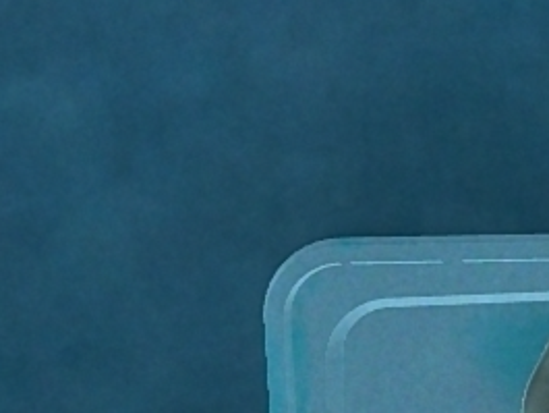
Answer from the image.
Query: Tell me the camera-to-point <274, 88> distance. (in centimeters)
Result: Close to 24.2 cm.
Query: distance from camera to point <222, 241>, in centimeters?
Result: It's roughly 25.2 cm from the lens.
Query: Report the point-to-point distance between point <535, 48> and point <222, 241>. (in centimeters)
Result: 8.9 cm or so.
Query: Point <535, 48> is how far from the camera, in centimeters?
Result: Approximately 23.3 cm.
